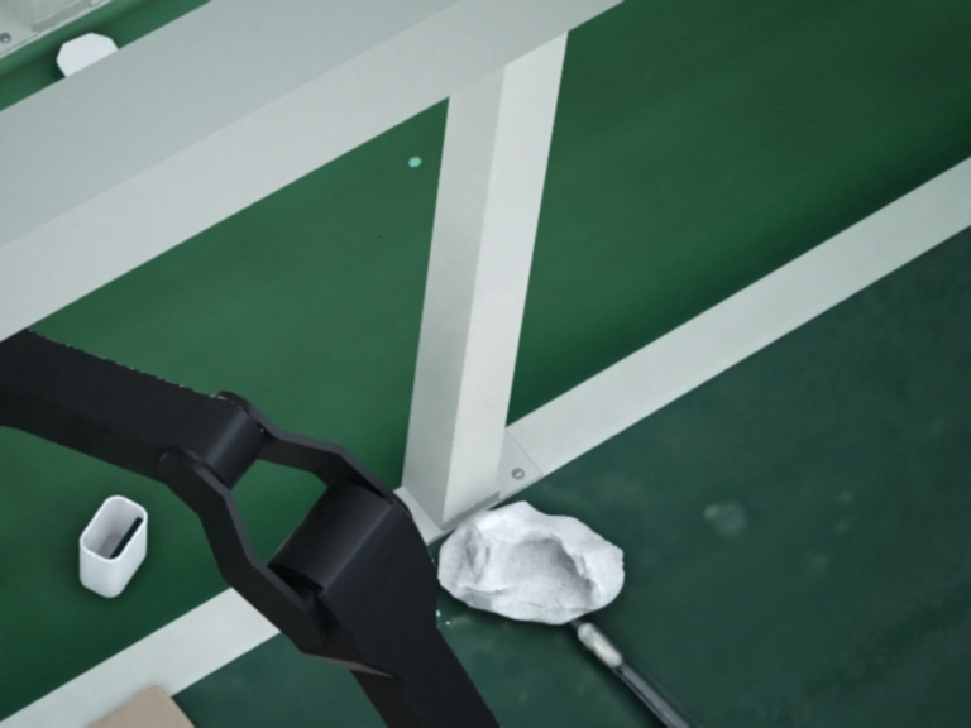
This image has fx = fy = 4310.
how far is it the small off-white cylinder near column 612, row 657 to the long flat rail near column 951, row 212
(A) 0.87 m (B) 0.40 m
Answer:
(B)
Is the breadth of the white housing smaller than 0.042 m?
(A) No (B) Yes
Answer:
(A)
